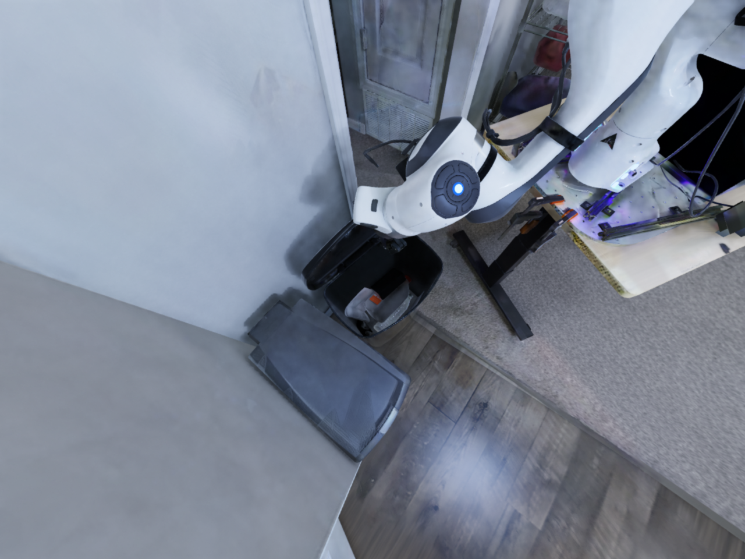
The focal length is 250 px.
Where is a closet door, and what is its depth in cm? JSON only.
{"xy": [405, 52], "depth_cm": 135.6}
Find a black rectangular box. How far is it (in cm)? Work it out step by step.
Location: (384, 292)
Endpoints: (375, 294), (401, 271)
Span in the image = √((401 − 375)² + (294 − 271)²) = 35 px
Actual span ≈ 15.3 cm
Distance = focal length × actual span / span in the image = 250 × 15.3 / 35 = 109.3 cm
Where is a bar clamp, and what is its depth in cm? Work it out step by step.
Location: (550, 234)
Endpoints: (516, 266), (574, 210)
Span in the image = √((574 − 516)² + (266 − 210)²) = 81 px
Actual span ≈ 24.0 cm
Distance = focal length × actual span / span in the image = 250 × 24.0 / 81 = 74.1 cm
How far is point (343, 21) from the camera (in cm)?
144.0
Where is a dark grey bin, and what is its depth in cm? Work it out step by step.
Location: (351, 403)
Endpoints: (267, 312), (389, 426)
Span in the image = √((389 − 267)² + (426 − 312)²) = 167 px
Actual span ≈ 47.1 cm
Distance = focal length × actual span / span in the image = 250 × 47.1 / 167 = 70.5 cm
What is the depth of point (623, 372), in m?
1.226
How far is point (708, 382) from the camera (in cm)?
118.9
